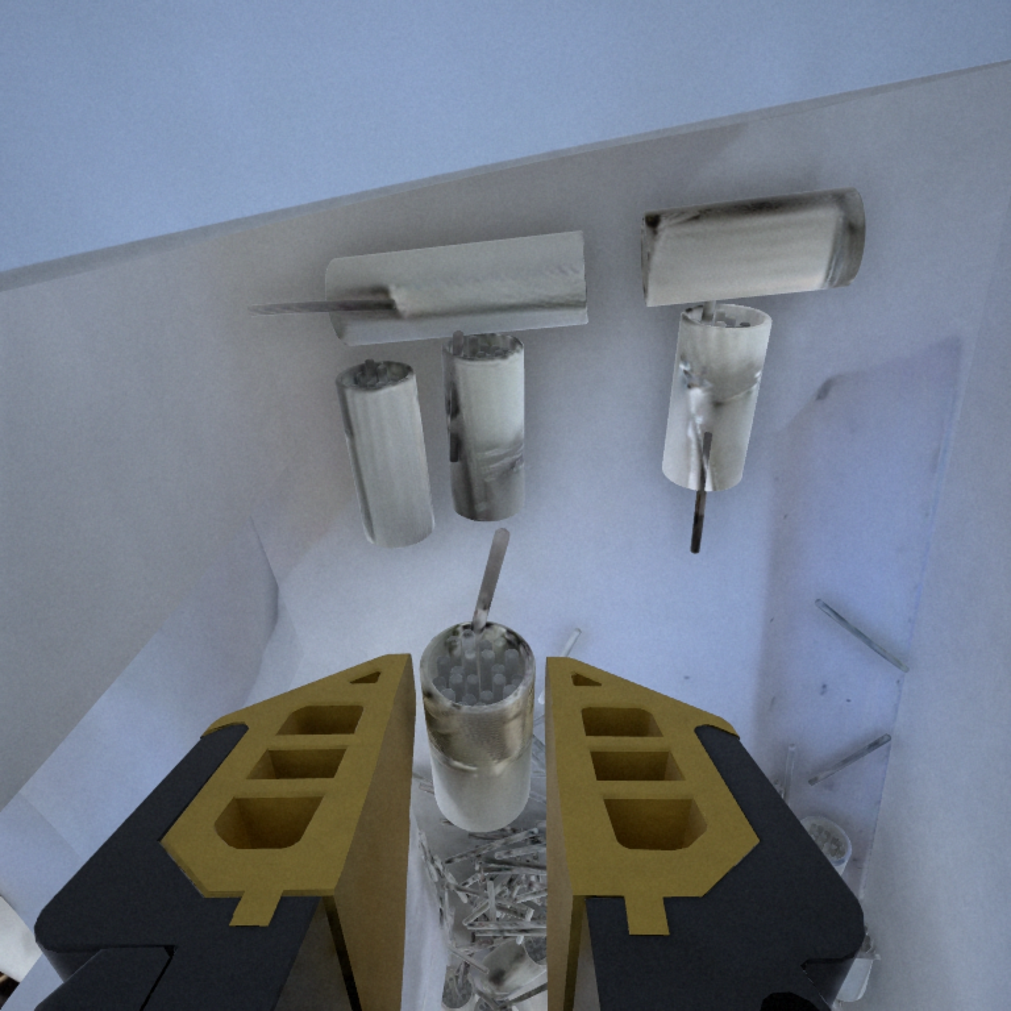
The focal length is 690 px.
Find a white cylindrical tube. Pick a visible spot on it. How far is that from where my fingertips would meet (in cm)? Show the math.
Where the fingertips would meet: at (479, 683), depth ≈ 12.9 cm
White cylindrical tube: at (475, 779), depth ≈ 12.6 cm
Forward = object depth − fingertip depth = 12.6 − 12.9 = -0.3 cm
Right of the fingertips ≈ -0.1 cm
Down from the fingertips ≈ 1.7 cm
Straight-line distance = √(forward² + right² + down²) = √((-0.3)² + (-0.1)² + 1.7²) = 1.7 cm
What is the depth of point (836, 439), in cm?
19.4
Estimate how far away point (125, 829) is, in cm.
7.4
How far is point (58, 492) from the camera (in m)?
0.113
